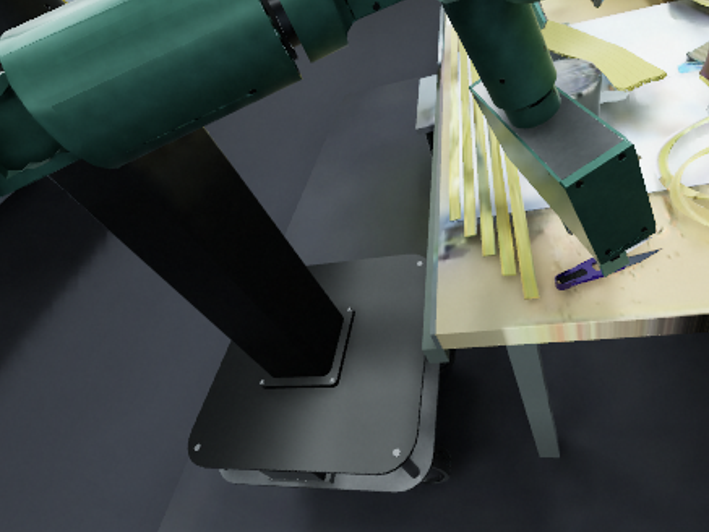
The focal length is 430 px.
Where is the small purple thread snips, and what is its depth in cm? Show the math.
Pixel: (570, 278)
Edge pixels: (554, 281), (593, 268)
Span in pixels = √((593 - 554)² + (281 - 268)²) = 41 px
Physical span ≈ 3.9 cm
Distance from the camera = focal length · physical span / span in pixels = 430 · 3.9 / 41 = 40.9 cm
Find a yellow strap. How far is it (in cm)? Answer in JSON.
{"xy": [471, 223], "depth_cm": 51.8}
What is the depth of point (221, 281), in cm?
65.5
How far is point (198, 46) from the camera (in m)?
0.154
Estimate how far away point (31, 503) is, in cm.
129.8
